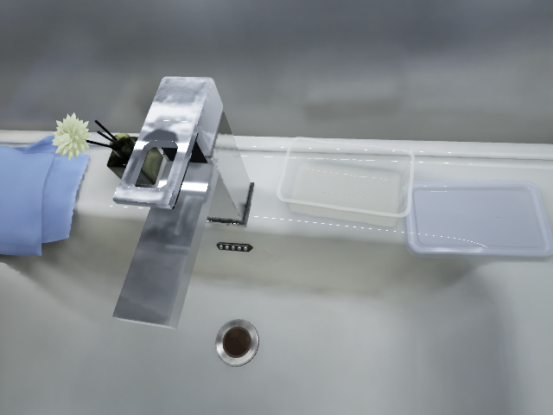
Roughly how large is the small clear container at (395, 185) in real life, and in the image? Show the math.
Actual size ≈ 13.2 cm
Opposite edges: (281, 173), (412, 189)
Size in pixels = √((412 - 281)² + (189 - 173)²) = 132 px
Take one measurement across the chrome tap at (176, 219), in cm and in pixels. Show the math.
Actual size ≈ 18.2 cm
Opposite edges: (134, 322), (222, 107)
Size in pixels = √((222 - 134)² + (322 - 107)²) = 232 px
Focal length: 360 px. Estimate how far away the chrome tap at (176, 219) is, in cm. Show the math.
Distance from the camera = focal length · actual size / size in pixels = 360 · 18.2 / 232 = 28.2 cm
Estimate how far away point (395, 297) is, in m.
0.444
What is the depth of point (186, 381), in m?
0.469
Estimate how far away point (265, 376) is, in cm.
46.1
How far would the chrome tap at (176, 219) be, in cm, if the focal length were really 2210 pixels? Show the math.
Distance from the camera = focal length · actual size / size in pixels = 2210 · 18.2 / 232 = 173.4 cm
